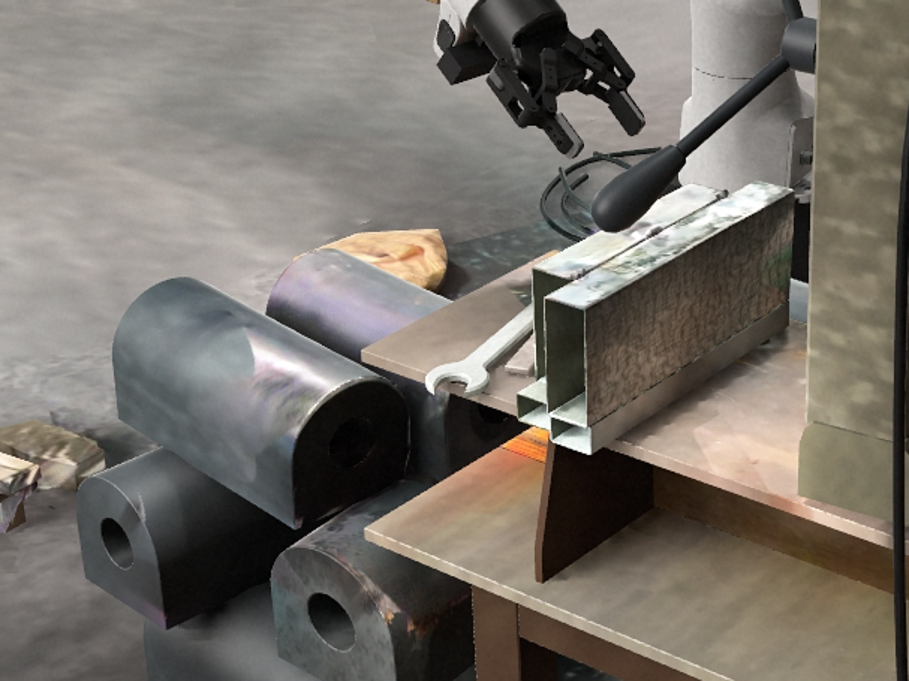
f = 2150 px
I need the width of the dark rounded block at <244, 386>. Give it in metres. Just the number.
0.17
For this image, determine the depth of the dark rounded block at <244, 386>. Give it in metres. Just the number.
2.08
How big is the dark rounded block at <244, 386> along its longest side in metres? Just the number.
0.33
